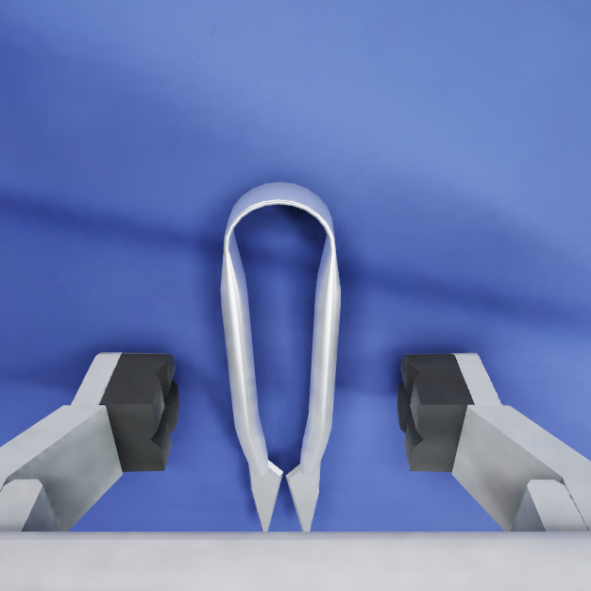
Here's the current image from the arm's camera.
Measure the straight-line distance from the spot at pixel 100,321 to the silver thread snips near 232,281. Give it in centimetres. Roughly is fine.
They're about 3 cm apart.
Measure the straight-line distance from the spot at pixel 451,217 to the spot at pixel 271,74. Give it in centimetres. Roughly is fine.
They're about 4 cm apart.
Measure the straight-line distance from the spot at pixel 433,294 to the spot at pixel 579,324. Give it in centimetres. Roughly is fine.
They're about 3 cm apart.
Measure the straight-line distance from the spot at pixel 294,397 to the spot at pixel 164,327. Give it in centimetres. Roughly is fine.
They're about 3 cm apart.
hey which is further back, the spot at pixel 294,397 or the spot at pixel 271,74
I think the spot at pixel 294,397.
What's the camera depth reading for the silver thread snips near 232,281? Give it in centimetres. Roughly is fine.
Roughly 9 cm.
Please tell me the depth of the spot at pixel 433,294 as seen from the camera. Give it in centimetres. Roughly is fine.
About 11 cm from the camera.
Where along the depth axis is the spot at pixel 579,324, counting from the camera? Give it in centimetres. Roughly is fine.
The spot at pixel 579,324 sits about 11 cm away.
